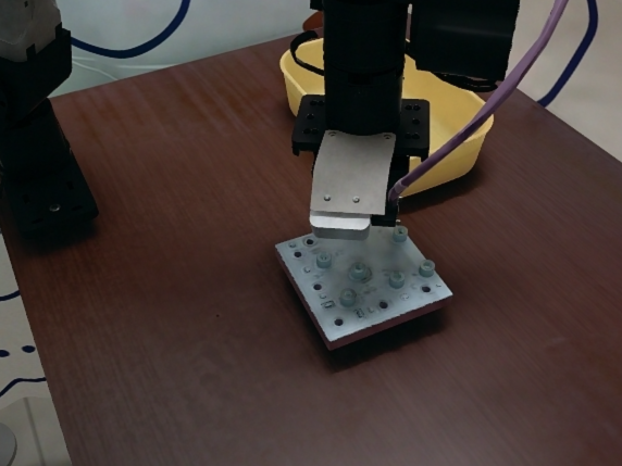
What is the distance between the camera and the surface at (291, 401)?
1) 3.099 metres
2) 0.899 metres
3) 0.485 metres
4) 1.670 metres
3)

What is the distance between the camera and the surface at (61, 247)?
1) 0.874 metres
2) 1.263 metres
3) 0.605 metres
3)

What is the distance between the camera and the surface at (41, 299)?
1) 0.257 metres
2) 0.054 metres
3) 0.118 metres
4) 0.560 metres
4)

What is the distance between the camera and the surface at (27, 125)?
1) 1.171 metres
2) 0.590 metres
2)

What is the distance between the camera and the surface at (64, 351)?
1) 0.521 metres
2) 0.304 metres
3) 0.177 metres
1)

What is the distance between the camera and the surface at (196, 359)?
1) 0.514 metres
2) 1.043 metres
1)

